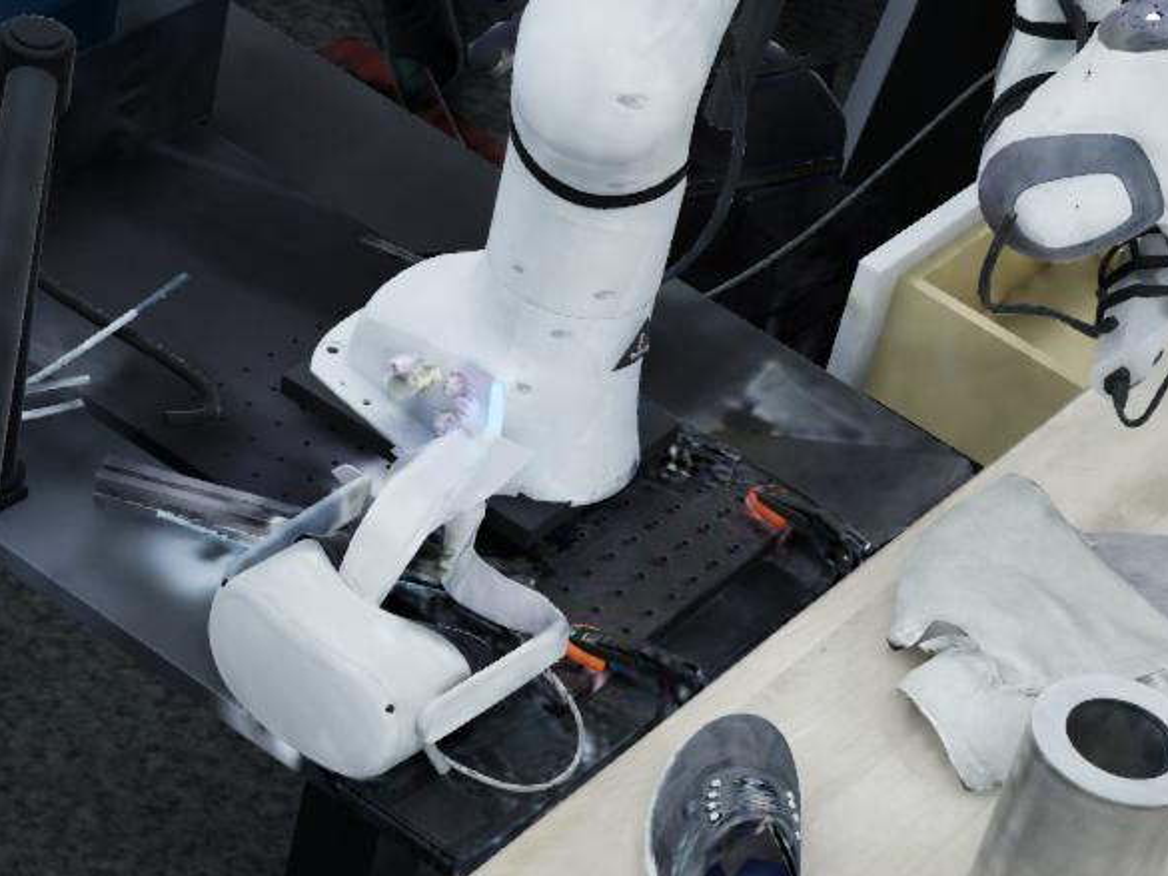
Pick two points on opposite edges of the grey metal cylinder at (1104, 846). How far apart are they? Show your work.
Real size ≈ 9.8 cm
Opposite edges: (996, 803), (1165, 870)
Size in pixels = √((1165 − 996)² + (870 − 803)²) = 182 px
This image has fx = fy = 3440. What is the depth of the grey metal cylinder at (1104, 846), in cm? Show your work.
Depth = focal length × real size / size in pixels = 3440 × 9.8 / 182 = 185.2 cm
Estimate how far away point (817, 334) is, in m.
3.550
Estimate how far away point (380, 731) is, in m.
2.004
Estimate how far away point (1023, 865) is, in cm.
184.9
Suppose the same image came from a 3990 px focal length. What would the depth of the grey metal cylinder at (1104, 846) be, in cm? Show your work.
Depth = focal length × real size / size in pixels = 3990 × 9.8 / 182 = 214.8 cm
